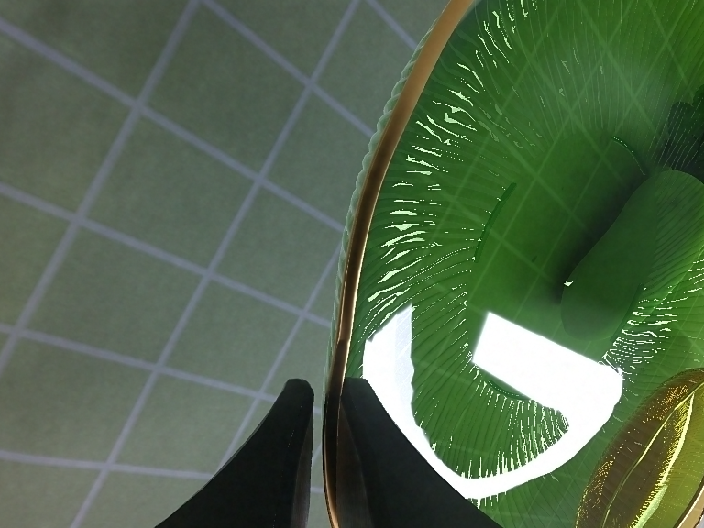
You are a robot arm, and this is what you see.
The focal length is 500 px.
1. Which is closer to the camera if you compare point column 36, row 54 and point column 119, row 356? Reply in plain English.
Point column 36, row 54 is nearer the lens.
2. Is it the case that point column 380, row 49 is closer to the camera than point column 101, row 362? Reply YES or NO.
NO
3. distance from camera to point column 60, row 312 (cm)? No need to be exact. Reply in plain English.
I'd say 16 centimetres.
4. Tell me how far into the scene point column 321, row 27 sits, measured from the camera. Give it in cm. No need to be exact. Reply in plain English.
About 18 centimetres.
5. In this photo, does point column 312, row 220 lie less than 9 centimetres from the point the shot was taken from? Reply YES or NO.
NO
